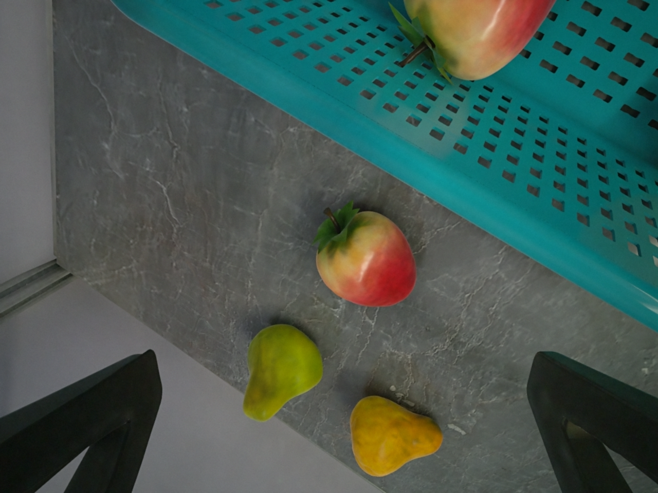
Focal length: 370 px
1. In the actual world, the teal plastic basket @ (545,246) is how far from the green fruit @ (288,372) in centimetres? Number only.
24.8
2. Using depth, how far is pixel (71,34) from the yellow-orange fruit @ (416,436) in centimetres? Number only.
43.9
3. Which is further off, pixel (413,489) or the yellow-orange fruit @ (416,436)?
pixel (413,489)
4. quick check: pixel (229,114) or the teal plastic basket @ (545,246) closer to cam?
teal plastic basket @ (545,246)
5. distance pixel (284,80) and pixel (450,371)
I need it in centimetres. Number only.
27.3
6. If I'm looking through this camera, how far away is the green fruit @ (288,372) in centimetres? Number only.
32.2
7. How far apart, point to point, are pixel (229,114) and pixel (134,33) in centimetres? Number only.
9.0
